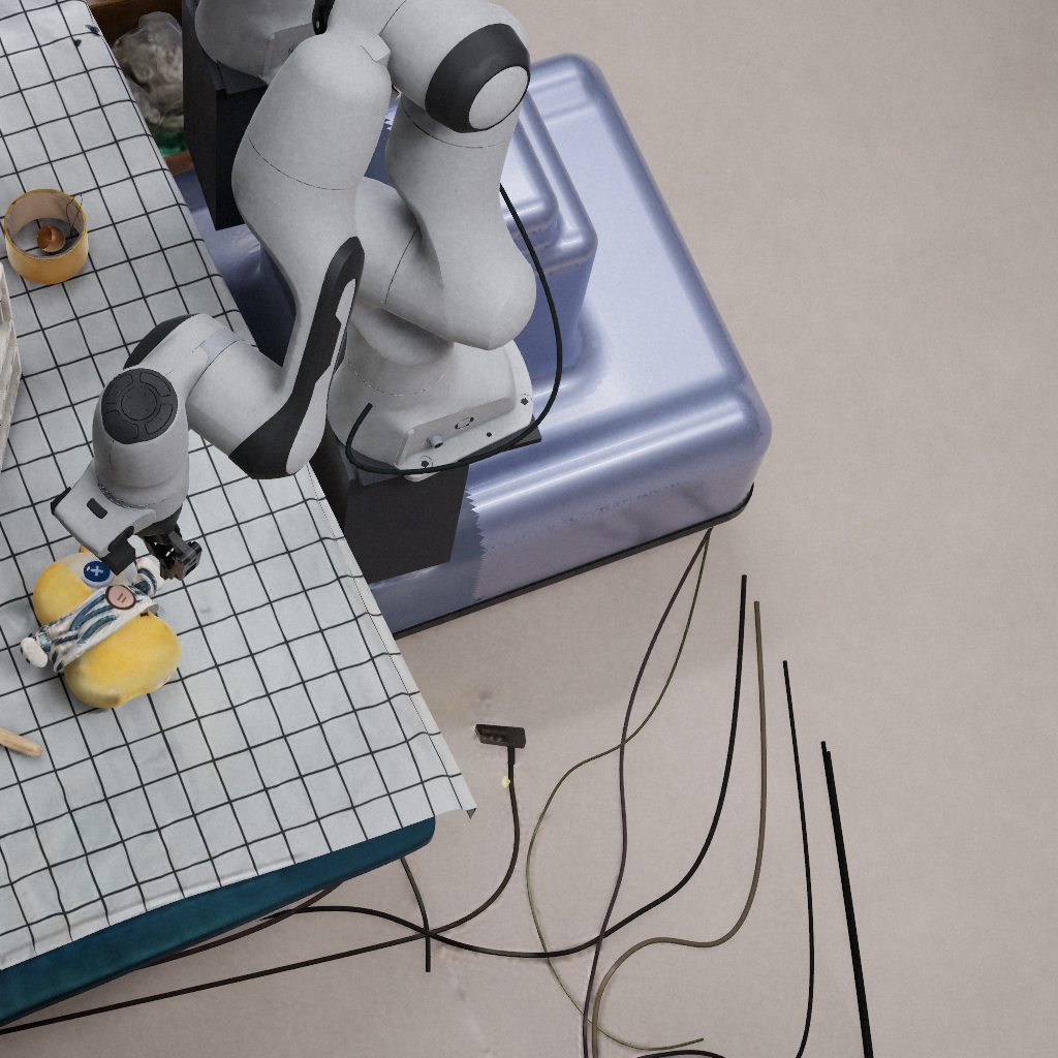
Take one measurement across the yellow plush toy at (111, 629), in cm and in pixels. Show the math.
Actual span: about 15.3 cm
Edge pixels: (34, 610), (180, 647)
Apparent span = sqrt((180 - 34)^2 + (647 - 610)^2) = 151 px
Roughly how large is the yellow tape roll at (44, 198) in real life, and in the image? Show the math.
Actual span: about 10.2 cm
Edge pixels: (45, 189), (45, 284)
Apparent span = 284 - 189 = 95 px
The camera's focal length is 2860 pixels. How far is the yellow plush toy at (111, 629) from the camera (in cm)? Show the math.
Distance from the camera = focal length * actual span / apparent span = 2860 * 15.3 / 151 = 289.8 cm
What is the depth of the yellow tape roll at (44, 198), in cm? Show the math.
Distance from the camera = focal length * actual span / apparent span = 2860 * 10.2 / 95 = 307.1 cm
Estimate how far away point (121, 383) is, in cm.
256.6
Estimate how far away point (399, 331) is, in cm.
286.1
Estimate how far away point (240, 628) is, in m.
2.982
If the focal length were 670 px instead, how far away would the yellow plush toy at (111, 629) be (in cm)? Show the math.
Distance from the camera = focal length * actual span / apparent span = 670 * 15.3 / 151 = 67.9 cm
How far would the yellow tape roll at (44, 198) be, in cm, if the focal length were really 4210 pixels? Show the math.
Distance from the camera = focal length * actual span / apparent span = 4210 * 10.2 / 95 = 452.0 cm
